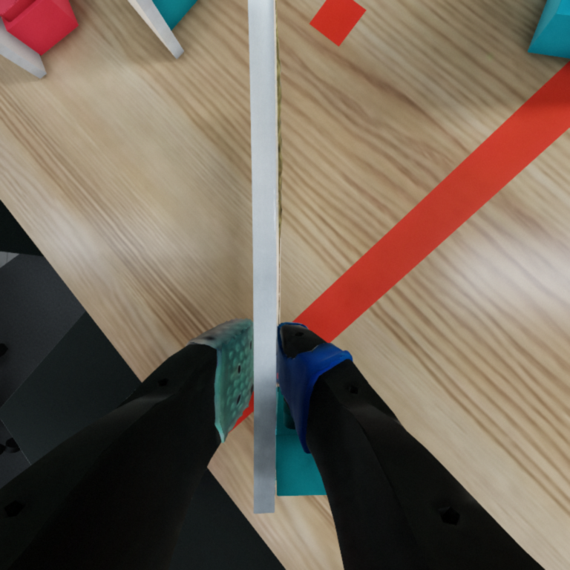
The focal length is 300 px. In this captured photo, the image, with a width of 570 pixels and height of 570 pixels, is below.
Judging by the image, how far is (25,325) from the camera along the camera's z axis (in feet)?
3.806

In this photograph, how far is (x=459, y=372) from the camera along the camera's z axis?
135mm

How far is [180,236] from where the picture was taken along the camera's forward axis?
167mm

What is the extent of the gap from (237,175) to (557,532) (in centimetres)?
21.7

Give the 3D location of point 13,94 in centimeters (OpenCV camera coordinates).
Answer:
(-17.5, -12.3, 19.4)

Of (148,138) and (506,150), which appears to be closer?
(506,150)

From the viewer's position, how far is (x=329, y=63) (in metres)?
0.147

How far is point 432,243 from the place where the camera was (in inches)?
5.39

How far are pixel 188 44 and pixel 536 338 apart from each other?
8.84 inches

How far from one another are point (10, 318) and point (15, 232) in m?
0.384

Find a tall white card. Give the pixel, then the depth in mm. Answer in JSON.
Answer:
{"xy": [269, 410], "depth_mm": 78}

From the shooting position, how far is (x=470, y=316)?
0.134m

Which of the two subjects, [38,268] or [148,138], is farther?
[38,268]

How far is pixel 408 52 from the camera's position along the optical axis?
139 mm

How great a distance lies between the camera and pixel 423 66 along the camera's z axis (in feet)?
0.450

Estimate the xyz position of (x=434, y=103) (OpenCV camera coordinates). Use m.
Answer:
(0.068, -0.082, 0.136)

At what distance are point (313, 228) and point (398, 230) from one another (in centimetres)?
4.0

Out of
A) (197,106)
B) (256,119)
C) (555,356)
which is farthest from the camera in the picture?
(197,106)
